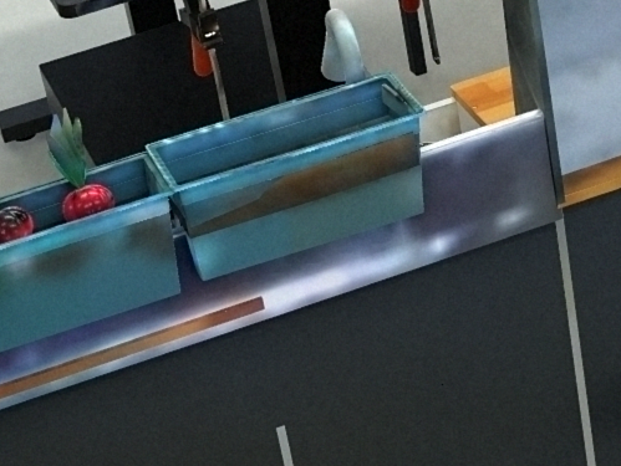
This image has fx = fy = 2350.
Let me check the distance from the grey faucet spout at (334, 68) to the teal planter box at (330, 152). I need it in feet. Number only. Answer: 0.7
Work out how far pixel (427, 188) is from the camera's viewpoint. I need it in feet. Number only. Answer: 7.8
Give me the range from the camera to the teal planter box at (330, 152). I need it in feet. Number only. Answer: 7.4
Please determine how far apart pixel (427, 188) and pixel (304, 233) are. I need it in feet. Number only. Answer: 0.5
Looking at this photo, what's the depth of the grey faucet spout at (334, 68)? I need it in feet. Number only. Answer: 8.0
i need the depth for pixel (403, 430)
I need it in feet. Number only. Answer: 8.3
